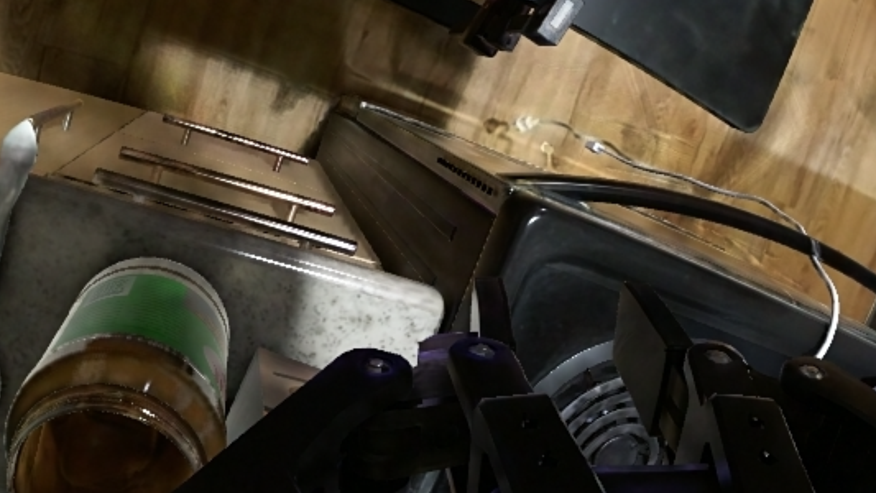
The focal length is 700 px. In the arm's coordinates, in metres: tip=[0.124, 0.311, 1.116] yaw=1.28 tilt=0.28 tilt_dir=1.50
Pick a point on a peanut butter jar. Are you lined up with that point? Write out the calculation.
Peanut butter jar: pixel (87, 413)
Where the gripper would land: (288, 88)
Gap right in the picture ≈ -0.172 m
Gap up in the picture ≈ -0.117 m
Picture right, in the arm's axes = (cos(yaw), sin(yaw)) = (cos(1.28), sin(1.28)) = (0.287, 0.958)
Picture up, in the arm's axes = (-sin(yaw), cos(yaw)) = (-0.958, 0.287)
Move = gap right × picture right + gap up × picture up = -0.172 × (0.287, 0.958) + (-0.117) × (-0.958, 0.287) = (0.063, -0.198) m
New position = tip + move = (0.124, 0.311) + (0.063, -0.198) = (0.187, 0.113) m
Distance to move = √(0.063² + (-0.198)²) = 0.208 m
Lined up (within 0.02 m)? 0.208 ≥ 0.02, so no
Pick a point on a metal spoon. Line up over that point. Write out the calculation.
Metal spoon: pixel (18, 150)
Where the gripper would land: (288, 88)
Gap right in the picture ≈ -0.216 m
Gap up in the picture ≈ 0.017 m (as if seen from straight overhead; perspective puts the point's pixel below the landing spot)
Picture right, in the arm's axes = (cos(yaw), sin(yaw)) = (cos(1.28), sin(1.28)) = (0.287, 0.958)
Picture up, in the arm's axes = (-sin(yaw), cos(yaw)) = (-0.958, 0.287)
Move = gap right × picture right + gap up × picture up = -0.216 × (0.287, 0.958) + 0.017 × (-0.958, 0.287) = (-0.078, -0.202) m
New position = tip + move = (0.124, 0.311) + (-0.078, -0.202) = (0.046, 0.109) m
Distance to move = √((-0.078)² + (-0.202)²) = 0.217 m
Lined up before moving (within 0.02 m)? 0.217 ≥ 0.02, so no
